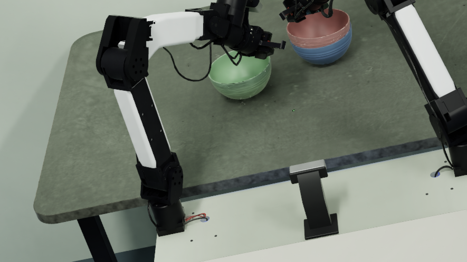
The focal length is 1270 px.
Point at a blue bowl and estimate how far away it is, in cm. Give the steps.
Location: (342, 46)
Endpoints: (297, 54), (351, 39)
Span in the image = √((351 − 297)² + (54 − 39)²) = 56 px
True span ≈ 12.7 cm
Depth = focal length × true span ÷ span in the image = 1270 × 12.7 ÷ 56 = 288.0 cm
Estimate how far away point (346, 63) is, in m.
2.92
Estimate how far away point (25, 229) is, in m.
3.77
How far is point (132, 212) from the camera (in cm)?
371.8
